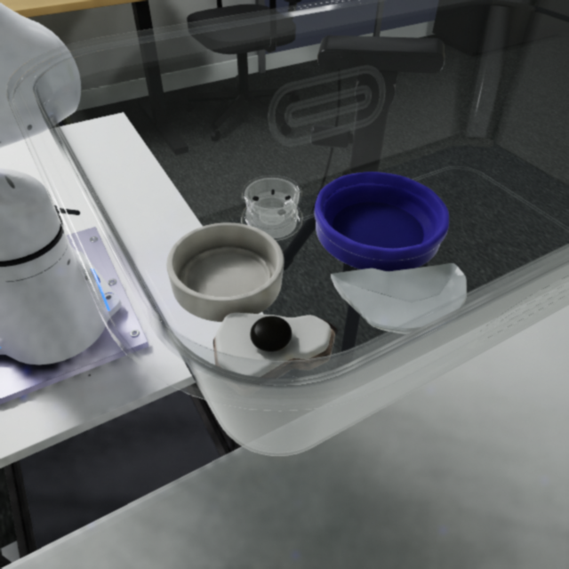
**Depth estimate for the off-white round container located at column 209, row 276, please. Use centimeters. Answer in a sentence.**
The z-distance from the camera to the off-white round container located at column 209, row 276 is 13.8cm.

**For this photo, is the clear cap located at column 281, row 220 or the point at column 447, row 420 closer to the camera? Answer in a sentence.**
Out of the clear cap located at column 281, row 220 and the point at column 447, row 420, closest to the camera is the clear cap located at column 281, row 220.

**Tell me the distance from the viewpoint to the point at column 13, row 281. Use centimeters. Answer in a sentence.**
The distance between the camera and the point at column 13, row 281 comes out to 58.0cm.

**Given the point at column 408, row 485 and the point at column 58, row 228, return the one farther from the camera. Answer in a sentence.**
Seen from the camera, of the point at column 408, row 485 and the point at column 58, row 228 the further one is the point at column 58, row 228.

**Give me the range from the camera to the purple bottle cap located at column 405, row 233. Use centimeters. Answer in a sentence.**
The camera sees the purple bottle cap located at column 405, row 233 at a depth of 15.3cm.

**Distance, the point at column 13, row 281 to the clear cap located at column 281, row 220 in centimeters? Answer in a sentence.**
The distance from the point at column 13, row 281 to the clear cap located at column 281, row 220 is 53.5cm.

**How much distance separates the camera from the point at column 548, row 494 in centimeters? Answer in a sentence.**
The camera is separated from the point at column 548, row 494 by 39.9cm.

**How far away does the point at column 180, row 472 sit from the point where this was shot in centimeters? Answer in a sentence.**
The z-distance from the camera to the point at column 180, row 472 is 112.7cm.

